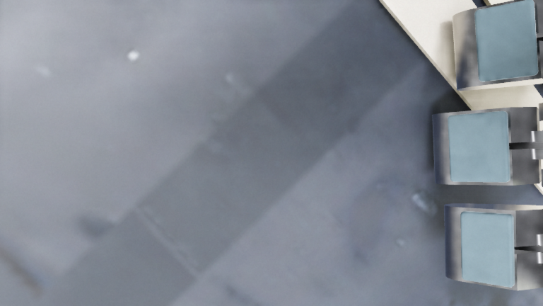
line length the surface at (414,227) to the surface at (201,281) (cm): 8.4
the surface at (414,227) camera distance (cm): 17.5
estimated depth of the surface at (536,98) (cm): 17.6
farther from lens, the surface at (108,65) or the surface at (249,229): surface at (249,229)
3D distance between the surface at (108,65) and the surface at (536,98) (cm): 15.7
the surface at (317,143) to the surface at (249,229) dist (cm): 3.7
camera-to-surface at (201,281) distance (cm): 15.0
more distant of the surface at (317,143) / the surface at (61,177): surface at (317,143)
